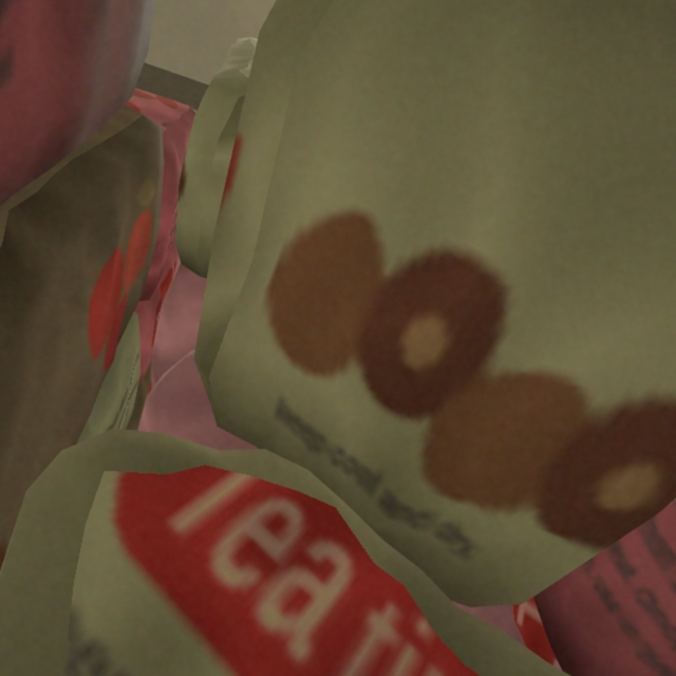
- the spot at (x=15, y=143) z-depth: 4 in.
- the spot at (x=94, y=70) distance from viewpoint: 5 in.
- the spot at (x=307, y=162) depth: 3 in.
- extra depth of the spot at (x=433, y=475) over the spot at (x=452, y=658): 1 in.
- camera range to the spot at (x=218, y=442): 5 in.
